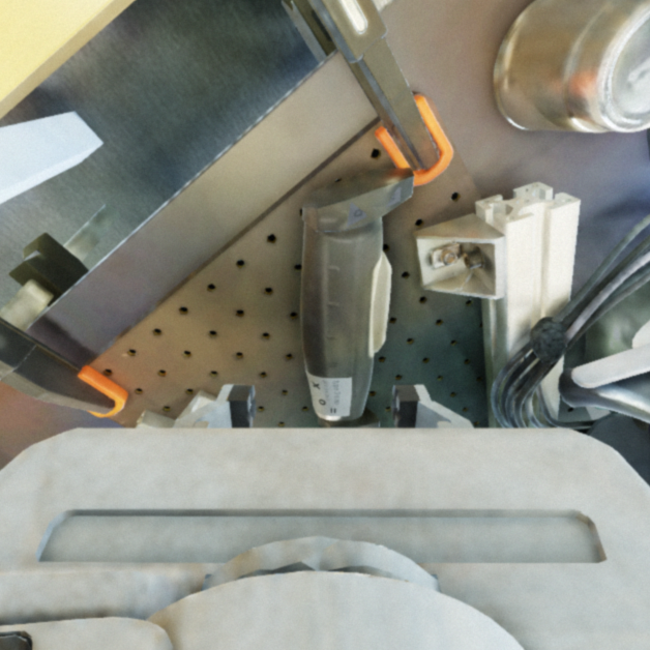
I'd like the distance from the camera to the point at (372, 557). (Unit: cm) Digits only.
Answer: 7.9
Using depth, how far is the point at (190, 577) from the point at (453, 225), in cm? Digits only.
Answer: 21.5
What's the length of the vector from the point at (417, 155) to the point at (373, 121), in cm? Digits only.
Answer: 3.5
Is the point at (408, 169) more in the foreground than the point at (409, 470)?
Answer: no
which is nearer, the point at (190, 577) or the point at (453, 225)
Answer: point at (190, 577)
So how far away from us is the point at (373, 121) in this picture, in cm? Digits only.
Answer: 21.1
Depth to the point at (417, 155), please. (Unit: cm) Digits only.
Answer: 19.8
